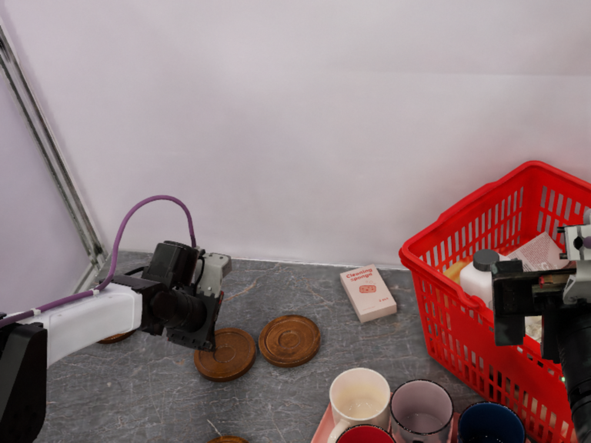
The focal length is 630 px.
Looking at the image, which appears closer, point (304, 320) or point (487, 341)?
point (487, 341)

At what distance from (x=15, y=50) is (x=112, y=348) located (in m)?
0.55

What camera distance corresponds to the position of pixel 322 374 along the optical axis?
1.05m

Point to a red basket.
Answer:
[450,223]

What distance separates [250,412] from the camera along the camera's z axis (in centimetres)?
101.5

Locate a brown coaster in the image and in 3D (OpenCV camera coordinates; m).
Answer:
(295,341), at (-0.001, 0.212, 1.107)

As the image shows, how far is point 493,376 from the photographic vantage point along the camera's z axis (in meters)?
0.91

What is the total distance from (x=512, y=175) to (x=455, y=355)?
30.3cm

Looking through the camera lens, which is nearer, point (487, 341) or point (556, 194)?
point (487, 341)

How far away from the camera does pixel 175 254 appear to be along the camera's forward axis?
0.91 m

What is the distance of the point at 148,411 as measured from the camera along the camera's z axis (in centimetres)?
104.2

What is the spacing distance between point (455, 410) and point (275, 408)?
28.4 centimetres

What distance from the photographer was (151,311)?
32.88 inches

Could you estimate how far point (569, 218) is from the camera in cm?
101.3

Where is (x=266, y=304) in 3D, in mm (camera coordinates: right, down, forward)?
(-55, 157, 1192)

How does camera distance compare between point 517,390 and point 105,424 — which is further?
point 105,424

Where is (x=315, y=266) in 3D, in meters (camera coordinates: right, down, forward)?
(0.041, 0.090, 1.253)

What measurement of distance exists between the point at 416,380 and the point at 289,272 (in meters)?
0.40

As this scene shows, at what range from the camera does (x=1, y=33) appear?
106.1cm
